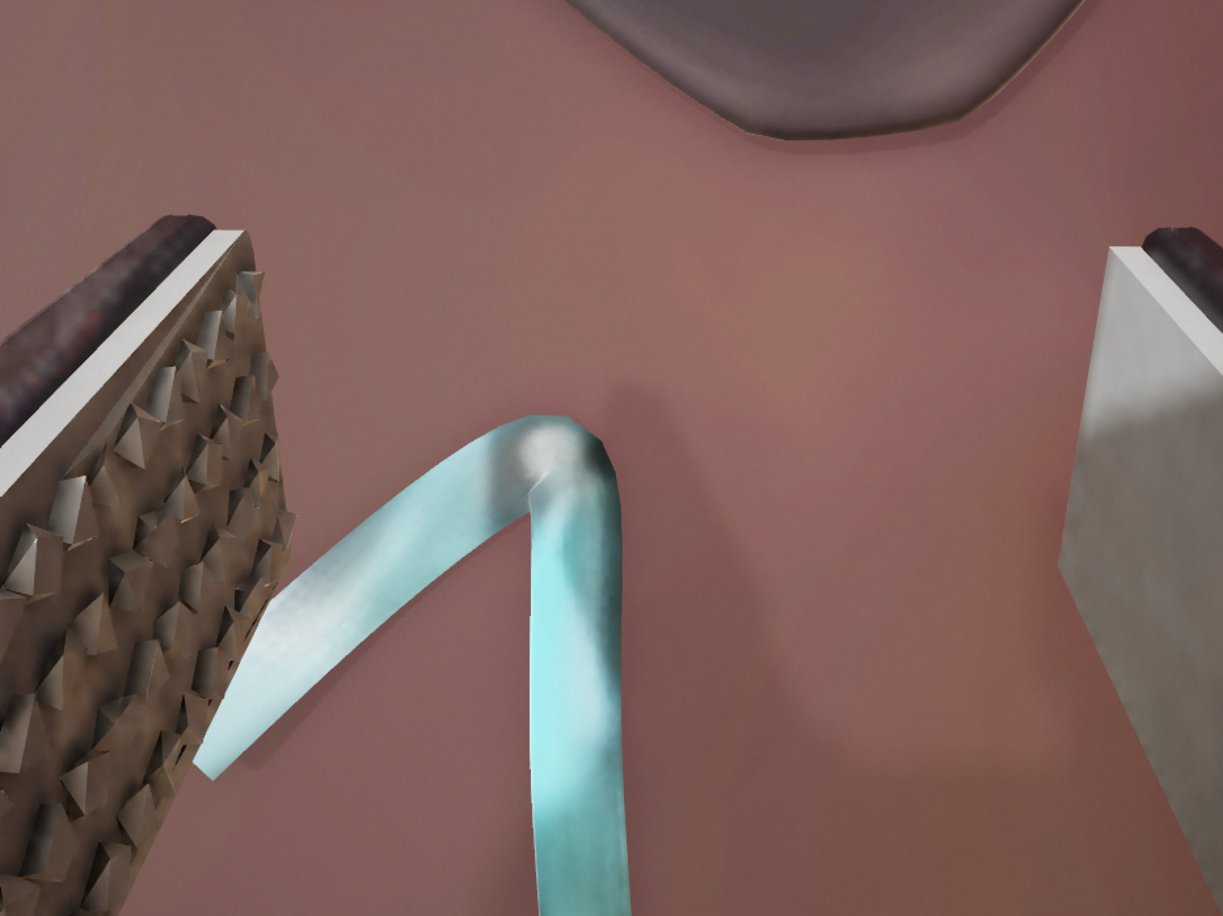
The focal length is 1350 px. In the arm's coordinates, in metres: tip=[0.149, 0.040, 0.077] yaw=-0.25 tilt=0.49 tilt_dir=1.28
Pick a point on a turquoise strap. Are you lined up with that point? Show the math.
Turquoise strap: pixel (518, 459)
Spot straight below the gripper: (659, 431)
Gap right in the picture ≈ -0.018 m
Gap up in the picture ≈ -0.003 m
Picture right, in the arm's axes = (cos(yaw), sin(yaw)) = (cos(-0.25), sin(-0.25)) = (0.969, -0.247)
Picture up, in the arm's axes = (-sin(yaw), cos(yaw)) = (0.247, 0.969)
Move = gap right × picture right + gap up × picture up = -0.018 × (0.969, -0.247) + (-0.003) × (0.247, 0.969) = (-0.018, 0.002) m
New position = tip + move = (0.149, 0.040) + (-0.018, 0.002) = (0.131, 0.042) m
Distance to move = √((-0.018)² + 0.002²) = 0.018 m
Lined up (within 0.02 m)? 0.018 < 0.02, so yes
